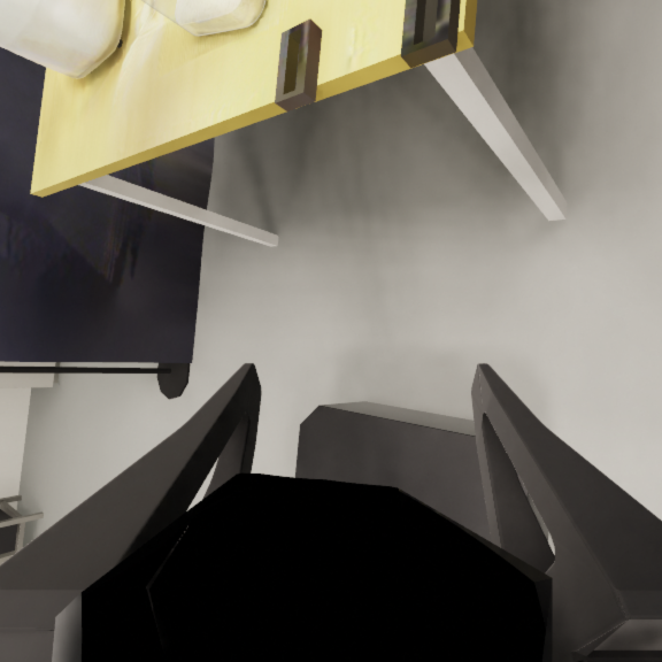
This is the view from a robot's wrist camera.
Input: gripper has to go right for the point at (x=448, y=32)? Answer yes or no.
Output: yes
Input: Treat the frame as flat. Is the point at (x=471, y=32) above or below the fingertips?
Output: above
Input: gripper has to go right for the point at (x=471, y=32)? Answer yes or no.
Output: yes
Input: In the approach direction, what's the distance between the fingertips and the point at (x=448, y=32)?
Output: 38.7 cm
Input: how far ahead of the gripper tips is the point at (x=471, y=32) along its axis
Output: 42.1 cm
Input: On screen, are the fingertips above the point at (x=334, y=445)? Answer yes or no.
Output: yes
